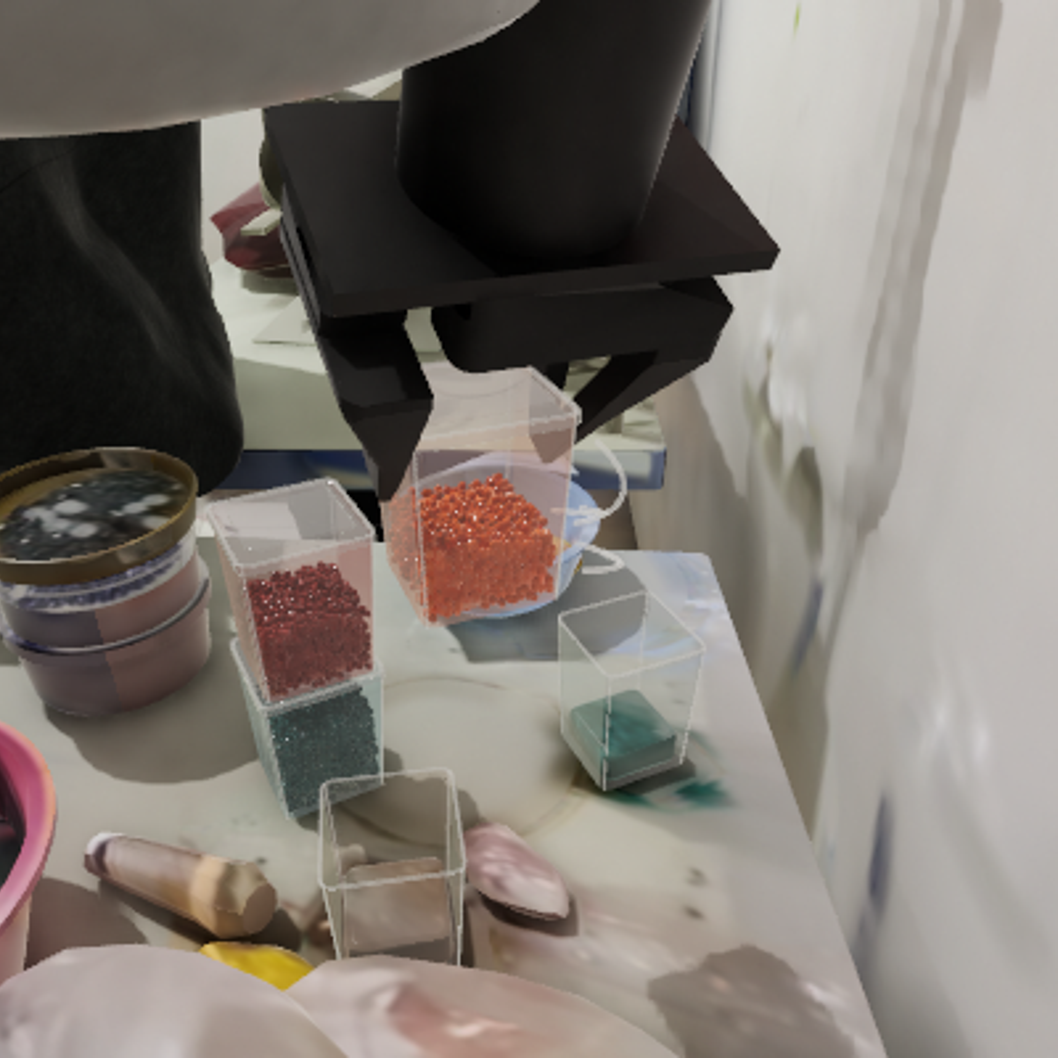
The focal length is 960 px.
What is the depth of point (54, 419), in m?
0.538
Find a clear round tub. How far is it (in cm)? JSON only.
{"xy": [152, 583], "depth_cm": 43.6}
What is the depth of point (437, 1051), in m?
0.291
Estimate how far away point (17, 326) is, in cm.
50.9
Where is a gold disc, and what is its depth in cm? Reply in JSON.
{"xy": [72, 509], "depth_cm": 45.5}
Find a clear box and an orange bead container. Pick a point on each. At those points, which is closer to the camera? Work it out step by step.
Clear box: pixel (630, 694), depth ~ 39.2 cm
Orange bead container: pixel (464, 519), depth ~ 27.0 cm
Compare the depths: 27.0 < 39.2
Closer: orange bead container
